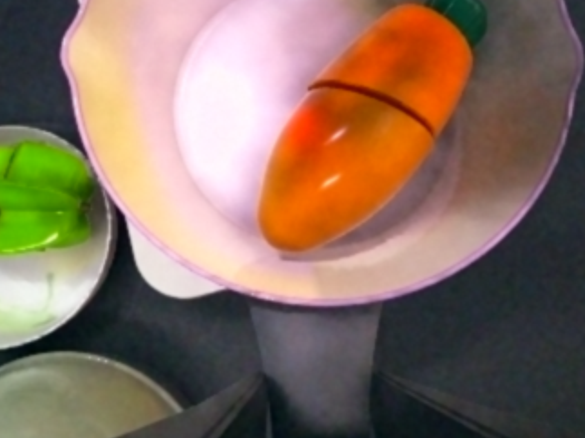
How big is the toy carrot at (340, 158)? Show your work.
Real size ≈ 4.3 cm
Endpoints: (274, 247), (383, 102)
Size in pixels = sqrt((383 - 274)^2 + (247 - 102)^2) = 181 px
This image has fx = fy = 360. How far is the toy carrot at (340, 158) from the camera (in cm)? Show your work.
Distance from the camera = focal length * real size / size in pixels = 360 * 4.3 / 181 = 8.6 cm
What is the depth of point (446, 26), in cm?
8.7
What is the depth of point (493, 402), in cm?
16.6
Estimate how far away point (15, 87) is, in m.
0.182
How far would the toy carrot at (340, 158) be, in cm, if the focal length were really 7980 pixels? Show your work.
Distance from the camera = focal length * real size / size in pixels = 7980 * 4.3 / 181 = 189.6 cm
